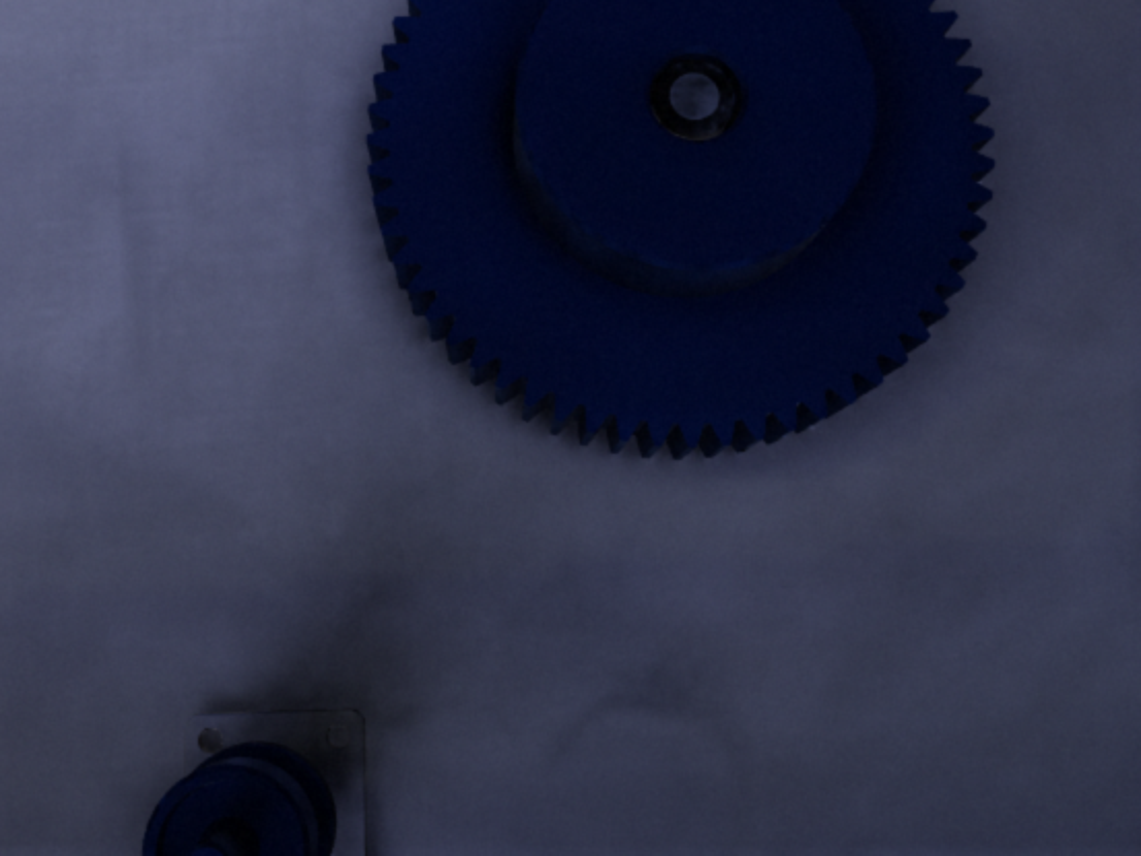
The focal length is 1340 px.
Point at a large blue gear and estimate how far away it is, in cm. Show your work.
Pixel: (692, 295)
Opposite edges: (371, 162), (994, 162)
Apparent span = 994 − 371 = 623 px
Real span ≈ 6.1 cm
Depth = focal length × real span / apparent span = 1340 × 6.1 / 623 = 13.1 cm
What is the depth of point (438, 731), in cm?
13.2
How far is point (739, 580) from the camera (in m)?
0.134
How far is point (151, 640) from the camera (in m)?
0.133
